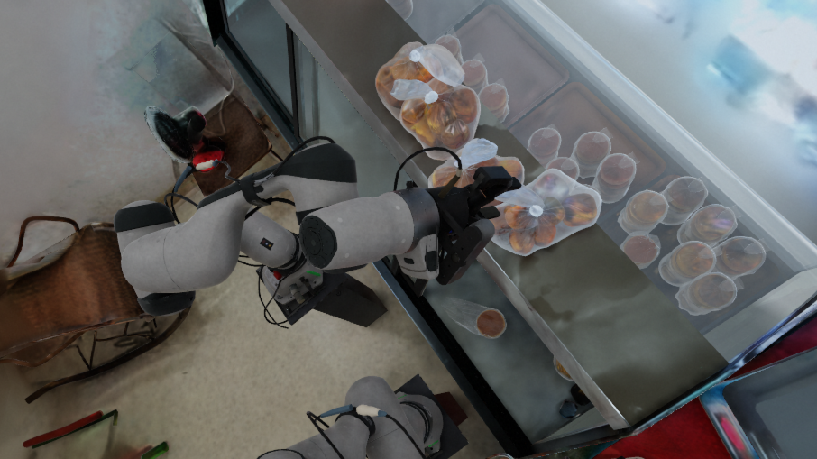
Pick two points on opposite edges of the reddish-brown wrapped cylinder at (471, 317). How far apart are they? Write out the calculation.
Real size ~ 18.1 cm
Opposite edges: (442, 308), (505, 328)
Apparent size = sqrt((505 - 442)**2 + (328 - 308)**2) = 66 px
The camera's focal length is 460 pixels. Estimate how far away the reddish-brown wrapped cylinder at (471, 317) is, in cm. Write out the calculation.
Depth = focal length * real size / apparent size = 460 * 18.1 / 66 = 126.2 cm
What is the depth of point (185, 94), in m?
2.086
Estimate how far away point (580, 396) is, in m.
1.209
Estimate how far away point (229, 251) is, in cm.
73.1
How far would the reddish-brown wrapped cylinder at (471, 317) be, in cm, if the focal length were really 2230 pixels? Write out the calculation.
Depth = focal length * real size / apparent size = 2230 * 18.1 / 66 = 611.6 cm
